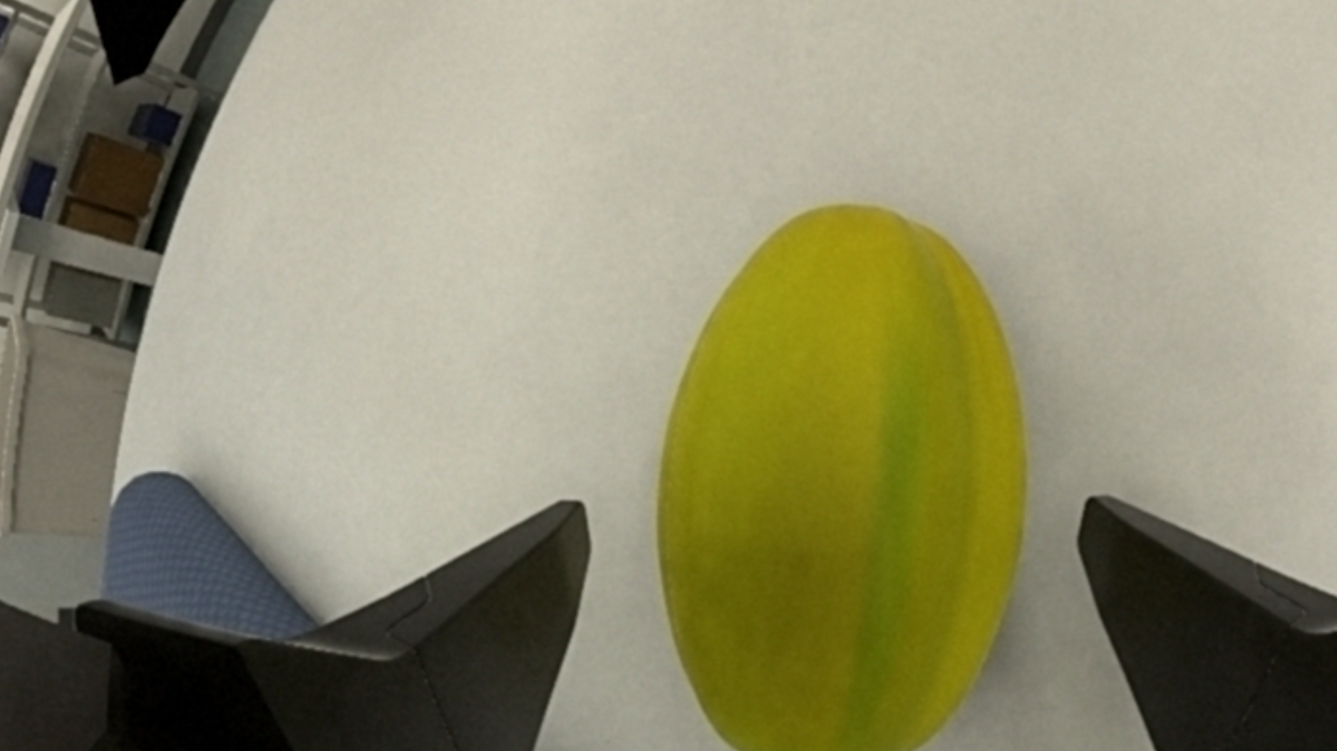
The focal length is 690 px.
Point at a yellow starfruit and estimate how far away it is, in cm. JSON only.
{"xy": [893, 412], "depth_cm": 9.2}
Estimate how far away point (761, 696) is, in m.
0.093
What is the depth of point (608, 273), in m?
0.186
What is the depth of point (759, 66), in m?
0.178
